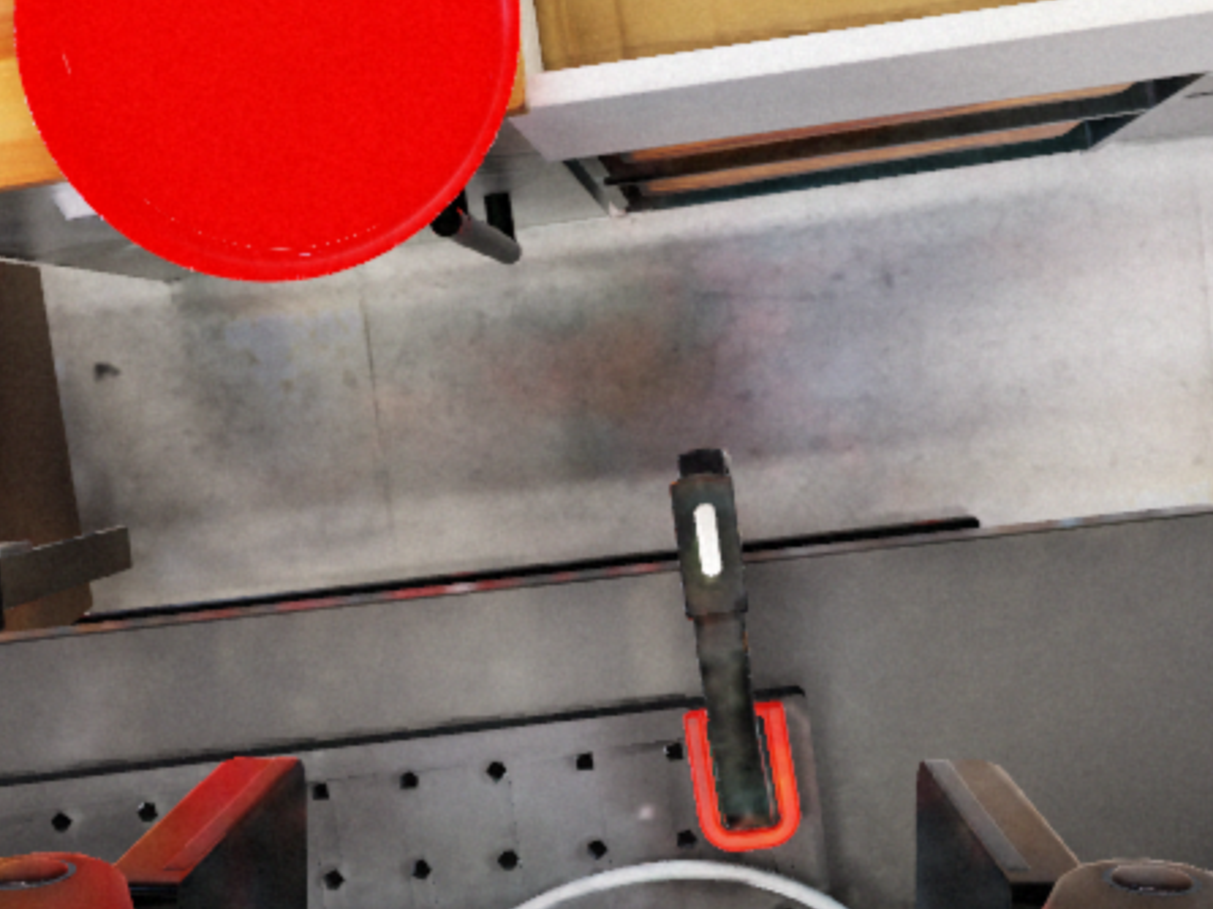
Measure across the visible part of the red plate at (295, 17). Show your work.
Actual size ≈ 18.2 cm
Opposite edges: (14, 46), (519, 46)
Size in the image = 519 − 14 = 505 px
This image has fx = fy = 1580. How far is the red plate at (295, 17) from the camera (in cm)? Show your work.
Depth = focal length × actual size ÷ size in the image = 1580 × 18.2 ÷ 505 = 56.9 cm
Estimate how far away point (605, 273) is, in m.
1.152
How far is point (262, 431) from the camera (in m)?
1.175
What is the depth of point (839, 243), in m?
1.140
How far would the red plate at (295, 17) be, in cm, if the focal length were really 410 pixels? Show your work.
Depth = focal length × actual size ÷ size in the image = 410 × 18.2 ÷ 505 = 14.8 cm
